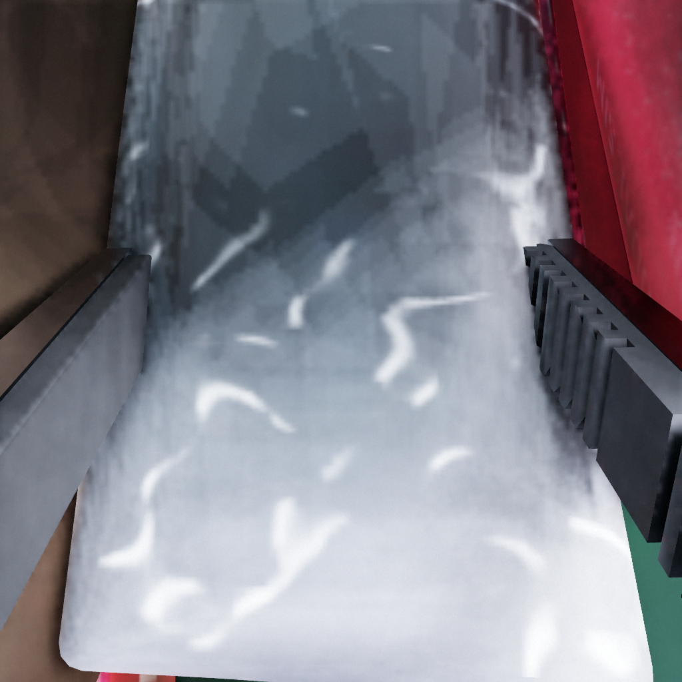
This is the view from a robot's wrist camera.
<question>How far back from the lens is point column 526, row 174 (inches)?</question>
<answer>3.9 in</answer>
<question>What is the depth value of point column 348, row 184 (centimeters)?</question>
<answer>9.6 cm</answer>
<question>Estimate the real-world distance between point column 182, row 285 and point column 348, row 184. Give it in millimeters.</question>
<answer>26 mm</answer>
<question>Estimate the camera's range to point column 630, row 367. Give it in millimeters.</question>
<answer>60 mm</answer>
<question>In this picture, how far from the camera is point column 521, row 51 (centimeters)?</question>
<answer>10.7 cm</answer>
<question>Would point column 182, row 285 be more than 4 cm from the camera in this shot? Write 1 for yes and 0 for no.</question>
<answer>1</answer>
